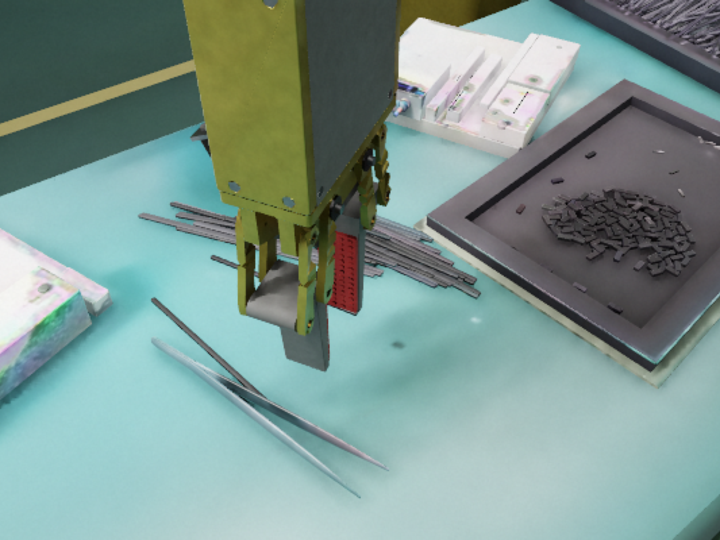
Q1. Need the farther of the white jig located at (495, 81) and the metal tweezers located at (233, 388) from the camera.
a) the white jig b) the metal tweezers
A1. a

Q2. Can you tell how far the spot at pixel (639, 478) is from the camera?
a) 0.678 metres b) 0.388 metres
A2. b

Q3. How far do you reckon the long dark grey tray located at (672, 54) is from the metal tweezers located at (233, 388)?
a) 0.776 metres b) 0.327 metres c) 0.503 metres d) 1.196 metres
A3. c

